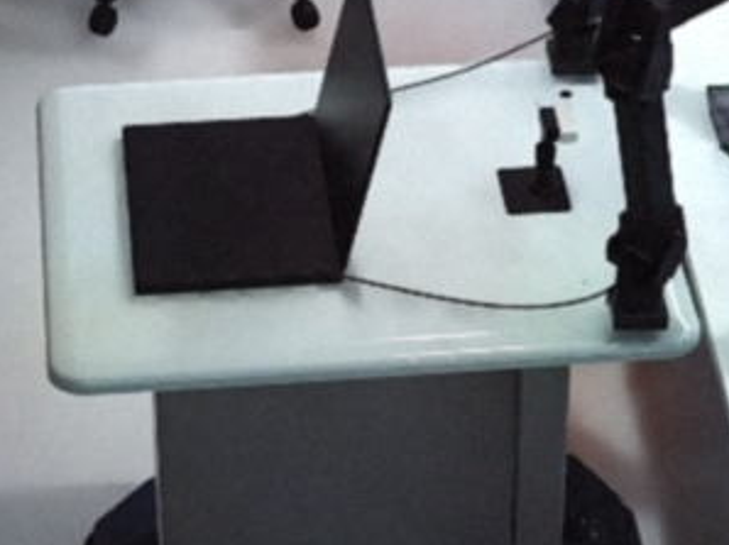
Is it pixel (605, 370) or pixel (404, 174) that's farther from the camera? Return JSON. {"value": "pixel (605, 370)"}
Would pixel (170, 186) be more than 280 cm from the camera in this shot? Return JSON. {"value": true}
Estimate the distance between the camera and the laptop @ (282, 223). Give it in cm. Return JSON. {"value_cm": 452}
